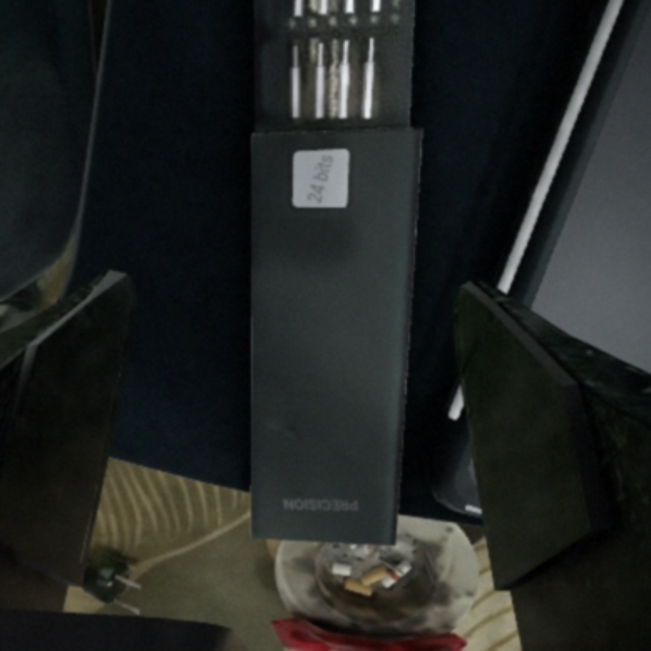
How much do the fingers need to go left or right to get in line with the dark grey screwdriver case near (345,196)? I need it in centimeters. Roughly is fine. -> For the dark grey screwdriver case near (345,196): 2 cm right.
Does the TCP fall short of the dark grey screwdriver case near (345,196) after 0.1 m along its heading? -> No
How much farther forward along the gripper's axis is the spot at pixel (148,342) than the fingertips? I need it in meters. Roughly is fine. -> Close to 0.04 m.
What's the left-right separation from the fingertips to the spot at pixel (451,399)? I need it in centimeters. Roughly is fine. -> 7 cm right, roughly.
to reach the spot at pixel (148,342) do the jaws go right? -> No
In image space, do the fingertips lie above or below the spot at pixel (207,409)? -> The fingertips appear above the spot at pixel (207,409) in the image.
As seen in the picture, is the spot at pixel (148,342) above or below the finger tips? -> In the picture, the spot at pixel (148,342) is below the finger tips.
